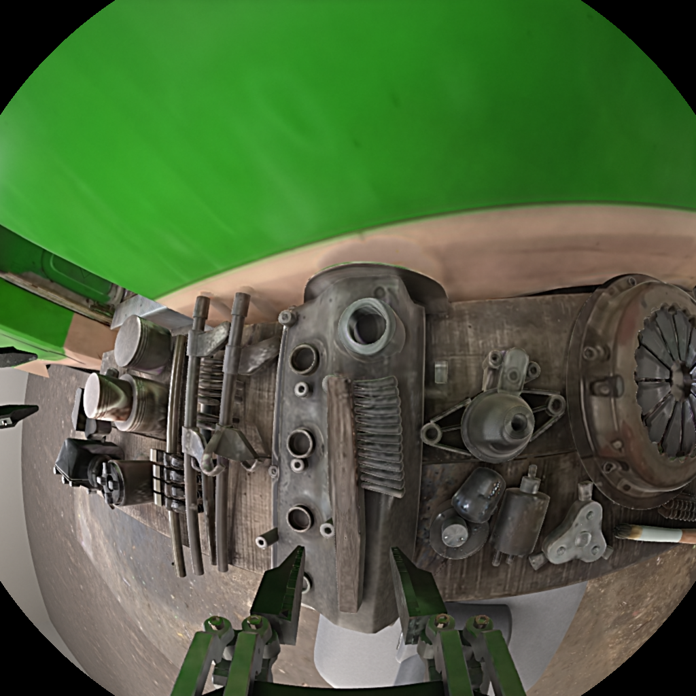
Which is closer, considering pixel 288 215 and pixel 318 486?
pixel 288 215

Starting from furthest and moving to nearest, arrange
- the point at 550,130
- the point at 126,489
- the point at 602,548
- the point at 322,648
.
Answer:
1. the point at 322,648
2. the point at 126,489
3. the point at 602,548
4. the point at 550,130

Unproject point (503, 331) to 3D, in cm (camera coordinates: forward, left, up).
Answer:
(24.6, -14.7, 1.6)

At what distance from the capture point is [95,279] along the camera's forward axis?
611 millimetres

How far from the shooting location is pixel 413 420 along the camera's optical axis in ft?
0.722

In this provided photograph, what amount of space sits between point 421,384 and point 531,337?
11.9 cm

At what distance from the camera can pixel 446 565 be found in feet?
0.666

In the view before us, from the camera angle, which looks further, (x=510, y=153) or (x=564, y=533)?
(x=564, y=533)

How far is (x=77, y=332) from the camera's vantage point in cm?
57.2

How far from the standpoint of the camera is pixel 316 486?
22.5 cm

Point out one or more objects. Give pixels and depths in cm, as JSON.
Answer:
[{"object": "long narrow bar", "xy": [341, 482], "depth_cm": 17.3}, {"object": "small piston", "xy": [102, 394], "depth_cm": 24.7}, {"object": "shift fork rod", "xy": [225, 446], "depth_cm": 25.2}]

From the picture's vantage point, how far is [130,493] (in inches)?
10.14

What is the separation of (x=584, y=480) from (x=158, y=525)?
531 mm

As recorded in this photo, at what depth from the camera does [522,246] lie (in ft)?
0.682

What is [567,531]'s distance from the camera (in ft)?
0.531

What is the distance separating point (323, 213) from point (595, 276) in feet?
0.997

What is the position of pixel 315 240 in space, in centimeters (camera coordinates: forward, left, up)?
(21.5, 2.5, 8.4)

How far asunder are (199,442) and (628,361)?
388 millimetres
